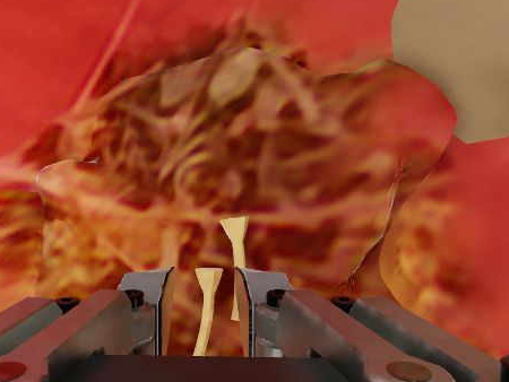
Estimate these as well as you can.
> Please report the distance between the fingertips and point (137, 52). Give it in m. Leave out the unit.
0.125
